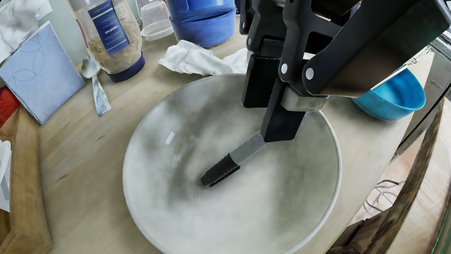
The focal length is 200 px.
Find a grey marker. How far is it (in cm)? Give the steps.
Position in the image: (211, 176)
Edges: (228, 152), (239, 168)
Apparent size = sqrt((239 - 228)**2 + (168 - 152)**2) = 19 px
True size ~ 1.5 cm
Depth = focal length * true size / apparent size = 200 * 1.5 / 19 = 15.8 cm
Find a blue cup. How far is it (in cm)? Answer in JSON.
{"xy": [191, 0], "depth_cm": 20.3}
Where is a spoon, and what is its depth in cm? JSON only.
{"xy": [102, 108], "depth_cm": 21.4}
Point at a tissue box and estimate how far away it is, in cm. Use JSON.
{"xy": [35, 87], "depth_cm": 17.2}
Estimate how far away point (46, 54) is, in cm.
16.3
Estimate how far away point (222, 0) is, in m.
0.218
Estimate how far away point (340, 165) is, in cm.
11.3
